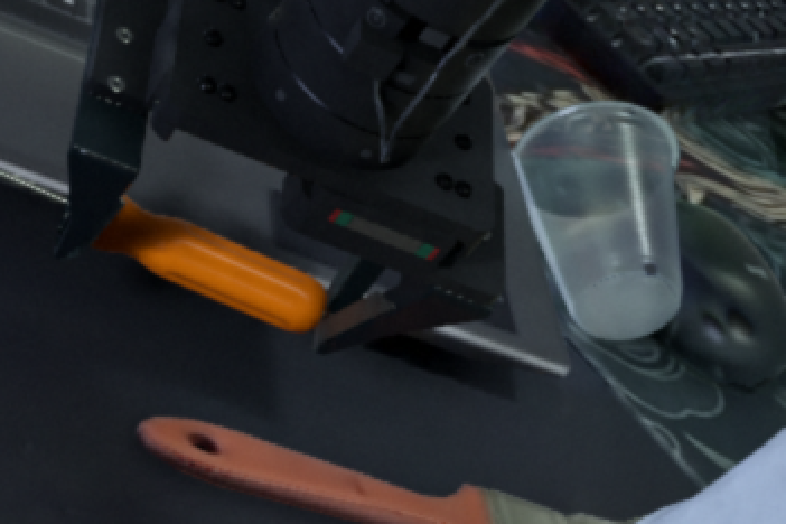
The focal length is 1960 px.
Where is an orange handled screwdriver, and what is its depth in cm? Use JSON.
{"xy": [202, 274], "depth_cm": 62.2}
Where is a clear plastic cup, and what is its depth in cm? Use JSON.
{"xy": [587, 155], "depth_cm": 80.6}
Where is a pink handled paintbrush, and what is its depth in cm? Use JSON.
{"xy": [303, 480], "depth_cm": 62.2}
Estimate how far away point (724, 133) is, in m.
1.03
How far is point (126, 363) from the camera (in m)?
0.64
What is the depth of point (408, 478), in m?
0.66
